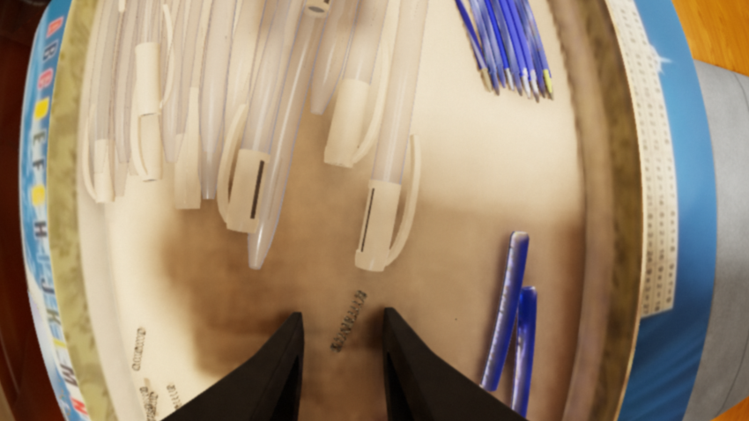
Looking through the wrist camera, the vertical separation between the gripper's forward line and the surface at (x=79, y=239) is 2.3 centimetres up.
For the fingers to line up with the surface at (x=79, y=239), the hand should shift 11.3 centimetres to the left.
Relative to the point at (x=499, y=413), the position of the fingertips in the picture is higher.
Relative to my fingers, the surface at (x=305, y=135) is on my left.
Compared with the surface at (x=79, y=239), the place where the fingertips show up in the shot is lower.
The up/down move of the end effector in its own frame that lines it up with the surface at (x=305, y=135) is 5.7 centimetres up.
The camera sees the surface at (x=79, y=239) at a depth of 11.4 centimetres.
